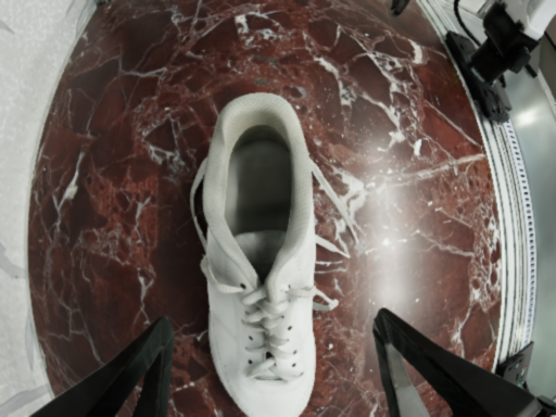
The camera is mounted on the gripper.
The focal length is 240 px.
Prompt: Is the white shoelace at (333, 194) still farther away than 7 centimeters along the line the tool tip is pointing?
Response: Yep

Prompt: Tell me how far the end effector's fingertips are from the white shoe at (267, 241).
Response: Distance from the fingertips to the white shoe at (267, 241): 7.9 centimeters.

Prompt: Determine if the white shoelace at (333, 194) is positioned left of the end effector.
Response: Nope

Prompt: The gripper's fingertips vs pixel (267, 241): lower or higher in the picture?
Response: In the picture, the gripper's fingertips appear lower than pixel (267, 241).

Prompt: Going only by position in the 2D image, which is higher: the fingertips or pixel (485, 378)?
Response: In the 2D image, the fingertips appear higher than pixel (485, 378).

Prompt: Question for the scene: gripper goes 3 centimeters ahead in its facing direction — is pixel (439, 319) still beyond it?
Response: Yep

